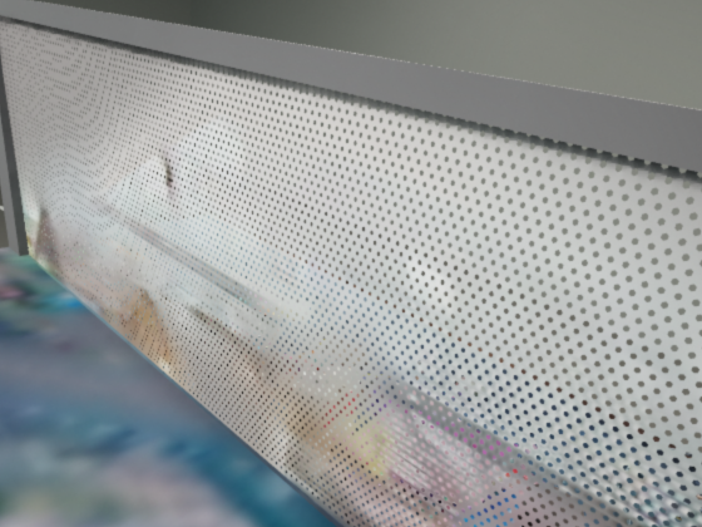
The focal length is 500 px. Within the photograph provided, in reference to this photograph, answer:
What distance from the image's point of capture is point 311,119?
0.549m

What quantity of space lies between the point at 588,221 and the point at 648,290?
6.5cm

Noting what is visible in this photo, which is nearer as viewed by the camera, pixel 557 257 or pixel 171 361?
pixel 557 257

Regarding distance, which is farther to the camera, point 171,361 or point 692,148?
point 171,361

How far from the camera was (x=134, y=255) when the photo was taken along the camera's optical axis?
90.2cm

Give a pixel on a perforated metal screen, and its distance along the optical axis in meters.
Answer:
(588, 437), 0.420 meters

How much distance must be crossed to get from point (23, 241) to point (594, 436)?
1344mm

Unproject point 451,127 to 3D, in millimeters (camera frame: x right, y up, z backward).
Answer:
(88, 118, -441)

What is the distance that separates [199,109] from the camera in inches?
26.74

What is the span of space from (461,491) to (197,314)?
0.483 m

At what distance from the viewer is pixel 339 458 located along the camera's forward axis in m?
0.650

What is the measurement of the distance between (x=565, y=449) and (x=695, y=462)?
97 millimetres

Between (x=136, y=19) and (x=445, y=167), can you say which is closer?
(x=445, y=167)

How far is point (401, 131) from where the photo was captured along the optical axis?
1.560 ft

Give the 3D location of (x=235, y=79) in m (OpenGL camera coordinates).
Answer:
(-0.141, 0.223, -0.620)

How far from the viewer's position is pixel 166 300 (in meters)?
0.863

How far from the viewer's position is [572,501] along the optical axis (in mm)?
445

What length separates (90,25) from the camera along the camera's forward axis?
789mm
